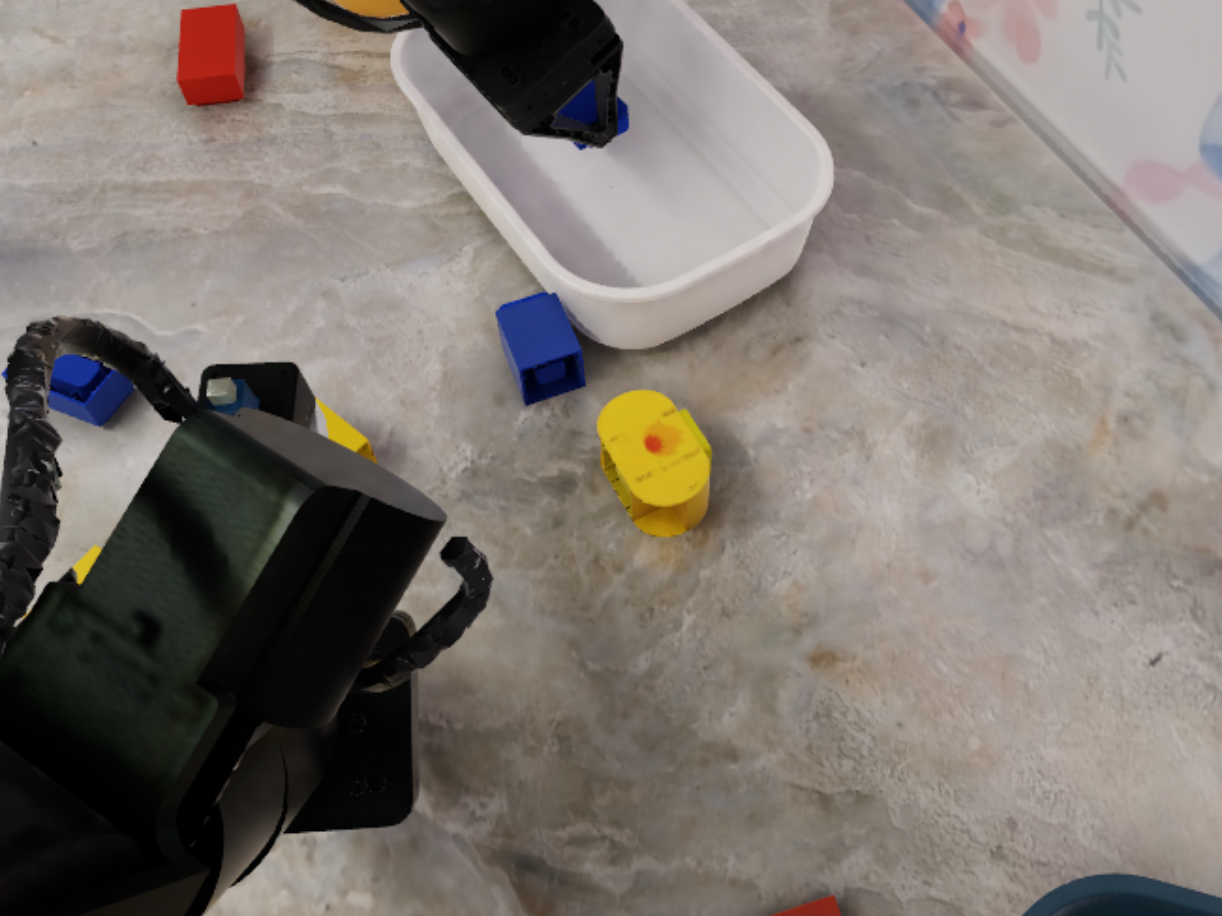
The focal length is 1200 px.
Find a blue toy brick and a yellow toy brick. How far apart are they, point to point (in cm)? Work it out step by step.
Blue toy brick: pixel (545, 321), depth: about 58.7 cm
Yellow toy brick: pixel (657, 464), depth: about 54.2 cm
Gap across the image: about 8.7 cm
Depth gap = 58.7 - 54.2 = 4.5 cm
Total distance = sqrt(gap across the image^2 + depth gap^2) = sqrt(8.7^2 + 4.5^2) = 9.8 cm
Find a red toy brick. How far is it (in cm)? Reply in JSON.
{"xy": [205, 36], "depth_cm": 71.3}
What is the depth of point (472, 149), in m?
0.695
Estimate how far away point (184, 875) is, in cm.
24.7
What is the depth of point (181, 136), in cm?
69.7
